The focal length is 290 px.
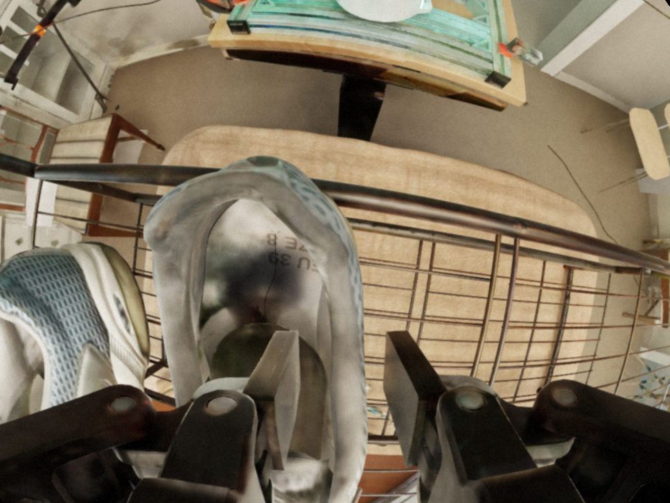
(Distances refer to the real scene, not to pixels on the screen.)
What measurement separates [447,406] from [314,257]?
0.04 meters

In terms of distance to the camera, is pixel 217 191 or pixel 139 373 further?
pixel 139 373

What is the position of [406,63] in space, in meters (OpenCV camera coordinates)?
(0.123, -0.320, 0.406)

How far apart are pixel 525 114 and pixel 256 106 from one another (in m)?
1.47

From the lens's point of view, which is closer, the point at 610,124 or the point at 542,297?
the point at 542,297

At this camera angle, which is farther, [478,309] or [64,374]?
[478,309]

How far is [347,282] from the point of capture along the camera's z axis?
76 millimetres

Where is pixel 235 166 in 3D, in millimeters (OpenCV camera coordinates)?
(-29, -25, 78)

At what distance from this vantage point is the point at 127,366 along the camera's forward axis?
5.19 inches

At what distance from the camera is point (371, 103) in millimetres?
605

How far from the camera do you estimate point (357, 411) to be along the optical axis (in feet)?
0.24

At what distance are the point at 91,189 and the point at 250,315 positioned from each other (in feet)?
0.89

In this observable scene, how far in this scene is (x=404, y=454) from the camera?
0.05 meters

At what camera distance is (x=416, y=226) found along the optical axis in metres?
0.47

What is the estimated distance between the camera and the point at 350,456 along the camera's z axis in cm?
6.5

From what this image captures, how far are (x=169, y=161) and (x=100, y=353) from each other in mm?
460

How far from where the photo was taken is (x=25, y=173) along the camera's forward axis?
0.14 meters
